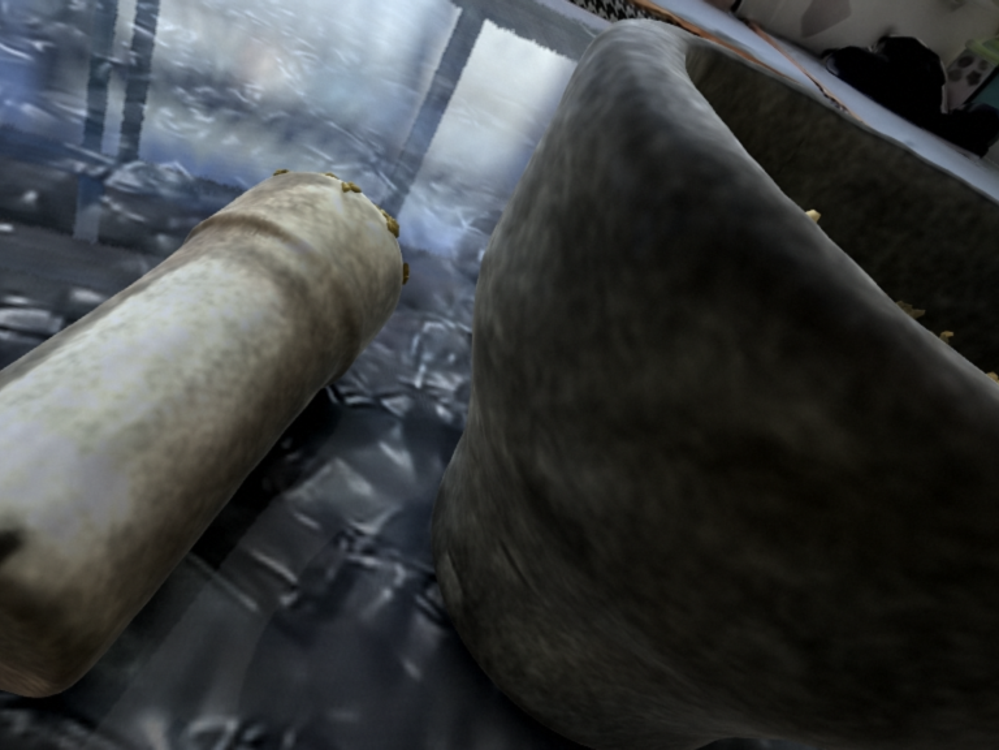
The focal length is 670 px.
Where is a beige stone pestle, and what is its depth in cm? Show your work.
Location: (194, 391)
Endpoints: (64, 329), (206, 528)
Size in pixels = √((206 - 64)² + (528 - 329)²) = 244 px
True size ≈ 3.3 cm
Distance = focal length × true size / size in pixels = 670 × 3.3 / 244 = 9.1 cm
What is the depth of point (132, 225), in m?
0.158
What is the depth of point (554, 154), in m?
0.078
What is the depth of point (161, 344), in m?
0.092
